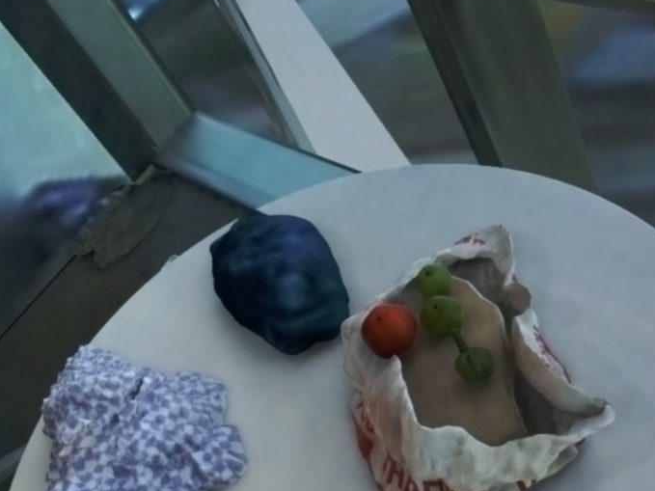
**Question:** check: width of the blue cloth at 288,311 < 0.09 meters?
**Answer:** No

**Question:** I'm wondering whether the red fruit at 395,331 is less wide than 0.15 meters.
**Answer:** Yes

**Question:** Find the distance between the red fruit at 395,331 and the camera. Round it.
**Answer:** I'd say 1.11 meters.

